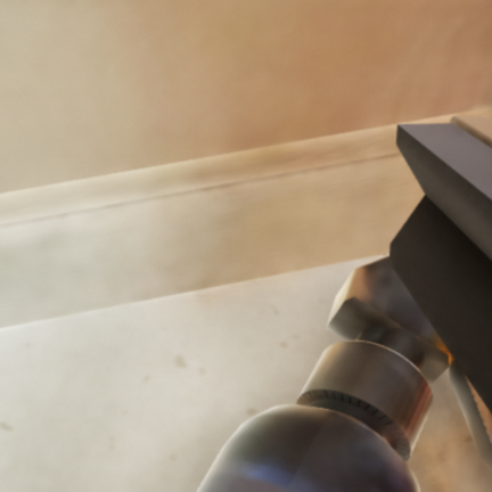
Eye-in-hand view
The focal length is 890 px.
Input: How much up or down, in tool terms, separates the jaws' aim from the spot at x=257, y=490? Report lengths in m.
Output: A correction of 0.073 meters down.
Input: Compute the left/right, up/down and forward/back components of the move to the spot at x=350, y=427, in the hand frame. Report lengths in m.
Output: That's 0.038 meters to the right, 0.066 meters down and 0.045 meters forward.
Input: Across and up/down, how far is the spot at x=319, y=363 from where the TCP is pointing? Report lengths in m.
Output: Shift it 0.036 meters to the right and 0.065 meters down.
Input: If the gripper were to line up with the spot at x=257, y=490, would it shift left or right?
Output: Right for the spot at x=257, y=490.
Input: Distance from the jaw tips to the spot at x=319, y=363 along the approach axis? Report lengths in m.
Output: 0.075 meters from the fingertips.
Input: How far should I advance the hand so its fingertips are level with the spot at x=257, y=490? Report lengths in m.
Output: About 0.032 meters.
